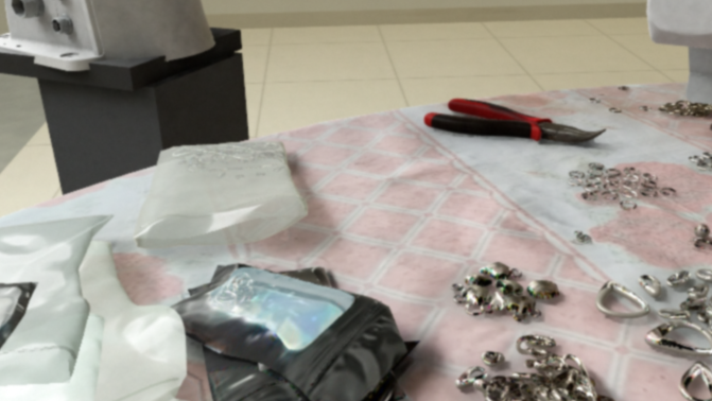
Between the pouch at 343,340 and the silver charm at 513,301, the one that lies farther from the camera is the silver charm.
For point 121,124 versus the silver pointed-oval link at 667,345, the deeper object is point 121,124.
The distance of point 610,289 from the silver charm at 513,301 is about 1.7 inches.
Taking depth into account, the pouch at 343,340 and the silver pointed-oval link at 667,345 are 4.6 inches apart.
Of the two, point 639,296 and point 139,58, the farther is point 139,58.
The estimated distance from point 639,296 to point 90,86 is 20.1 inches.
